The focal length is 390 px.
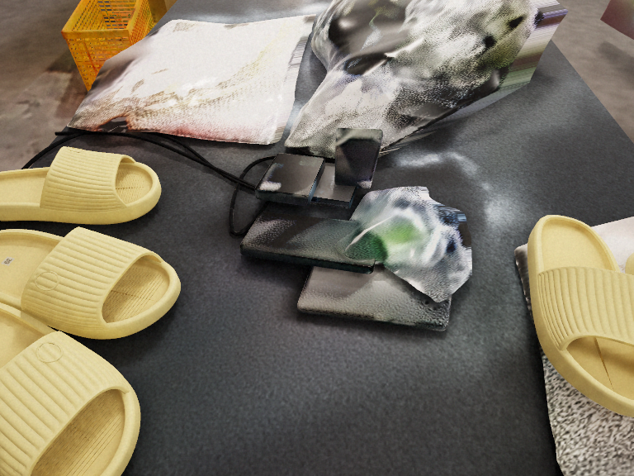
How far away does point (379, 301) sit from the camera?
17.17 inches

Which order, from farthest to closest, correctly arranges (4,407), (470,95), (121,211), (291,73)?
(291,73)
(470,95)
(121,211)
(4,407)

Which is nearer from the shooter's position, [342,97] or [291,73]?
[342,97]

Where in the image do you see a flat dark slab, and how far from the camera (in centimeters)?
[306, 240], 47.8 centimeters

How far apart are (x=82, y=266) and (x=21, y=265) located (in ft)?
0.37

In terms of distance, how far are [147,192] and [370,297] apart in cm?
32.8

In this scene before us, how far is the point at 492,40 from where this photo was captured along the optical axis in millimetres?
672

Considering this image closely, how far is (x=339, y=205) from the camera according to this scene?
54.1 cm

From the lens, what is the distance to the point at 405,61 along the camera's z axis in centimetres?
60.2

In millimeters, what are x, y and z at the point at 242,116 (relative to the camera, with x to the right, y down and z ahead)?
(-129, -209, 672)

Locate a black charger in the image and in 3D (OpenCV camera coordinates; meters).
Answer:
[291, 183], at (-0.034, -0.075, 0.529)

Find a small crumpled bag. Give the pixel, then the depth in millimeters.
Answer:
[416, 220], 499 millimeters

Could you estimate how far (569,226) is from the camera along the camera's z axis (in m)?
0.50

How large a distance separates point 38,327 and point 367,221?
1.224ft

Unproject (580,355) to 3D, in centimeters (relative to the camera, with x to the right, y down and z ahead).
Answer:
(24.9, 11.1, 36.8)

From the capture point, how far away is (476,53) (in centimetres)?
65.7

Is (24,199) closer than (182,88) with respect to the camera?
Yes

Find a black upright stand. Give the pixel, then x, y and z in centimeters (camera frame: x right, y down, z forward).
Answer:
[362, 157], at (5.6, -9.8, 47.2)

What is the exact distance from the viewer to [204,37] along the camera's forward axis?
85.9 centimetres

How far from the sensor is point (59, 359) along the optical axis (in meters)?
0.33

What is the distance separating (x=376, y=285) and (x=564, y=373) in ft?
0.65
